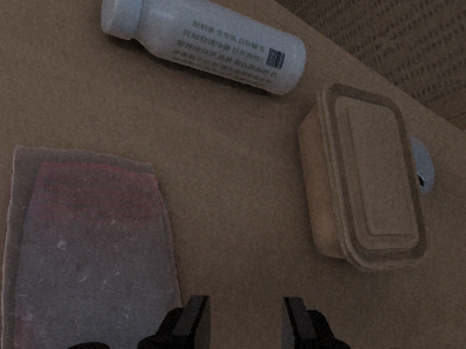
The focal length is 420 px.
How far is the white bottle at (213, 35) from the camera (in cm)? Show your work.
Real span ≈ 14.4 cm
Edges: (141, 13), (304, 64)
Span in the image = √((304 − 141)² + (64 − 13)²) = 171 px
Distance from the camera = focal length × real span / span in the image = 420 × 14.4 / 171 = 35.4 cm
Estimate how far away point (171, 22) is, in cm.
30.1
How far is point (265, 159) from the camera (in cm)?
38.6
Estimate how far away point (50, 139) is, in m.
0.281
